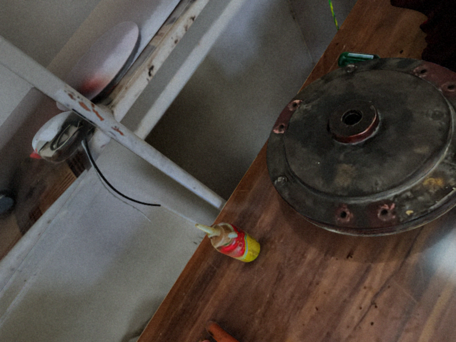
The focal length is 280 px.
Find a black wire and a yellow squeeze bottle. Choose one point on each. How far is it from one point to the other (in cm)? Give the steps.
Black wire: at (123, 195), depth ~ 29.3 cm
Yellow squeeze bottle: at (224, 238), depth ~ 32.0 cm
Difference across the image ~ 11.9 cm
Depth difference = 32.0 - 29.3 = 2.7 cm
Straight-line distance = sqrt(difference across the image**2 + depth difference**2) = sqrt(11.9**2 + 2.7**2) = 12.2 cm
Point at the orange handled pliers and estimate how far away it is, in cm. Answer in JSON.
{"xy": [223, 335], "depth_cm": 32.8}
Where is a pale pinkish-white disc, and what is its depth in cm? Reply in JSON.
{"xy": [108, 63], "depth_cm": 31.5}
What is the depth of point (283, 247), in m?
0.357
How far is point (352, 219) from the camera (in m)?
0.262
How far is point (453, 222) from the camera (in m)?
0.278
